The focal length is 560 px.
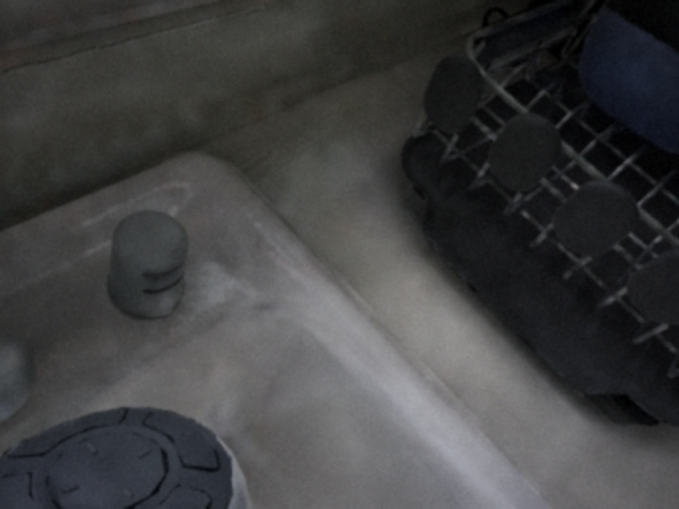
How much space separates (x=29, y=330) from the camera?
0.998 ft

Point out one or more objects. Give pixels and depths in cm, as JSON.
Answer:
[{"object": "grey air gap cap", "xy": [148, 256], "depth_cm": 29.0}]

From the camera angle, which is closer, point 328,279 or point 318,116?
point 328,279

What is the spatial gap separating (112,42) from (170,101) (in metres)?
0.078

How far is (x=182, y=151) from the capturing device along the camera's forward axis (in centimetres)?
42.3

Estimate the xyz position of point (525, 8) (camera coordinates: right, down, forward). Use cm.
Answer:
(24.3, -32.1, 73.9)

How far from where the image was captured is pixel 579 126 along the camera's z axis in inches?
23.11

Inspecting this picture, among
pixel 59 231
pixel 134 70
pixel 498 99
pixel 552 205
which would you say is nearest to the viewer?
pixel 59 231

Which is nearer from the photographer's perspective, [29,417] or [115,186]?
[29,417]

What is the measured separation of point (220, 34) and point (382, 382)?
265mm

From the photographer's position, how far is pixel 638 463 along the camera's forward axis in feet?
1.303

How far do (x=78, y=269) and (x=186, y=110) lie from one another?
15.9 cm

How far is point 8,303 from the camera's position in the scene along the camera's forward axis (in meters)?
0.309

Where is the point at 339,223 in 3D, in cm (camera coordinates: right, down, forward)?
(0.0, -2.4, 43.5)

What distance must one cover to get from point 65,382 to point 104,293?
0.190ft

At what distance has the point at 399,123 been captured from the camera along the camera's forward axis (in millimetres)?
532

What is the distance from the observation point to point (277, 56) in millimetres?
463

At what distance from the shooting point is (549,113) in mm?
582
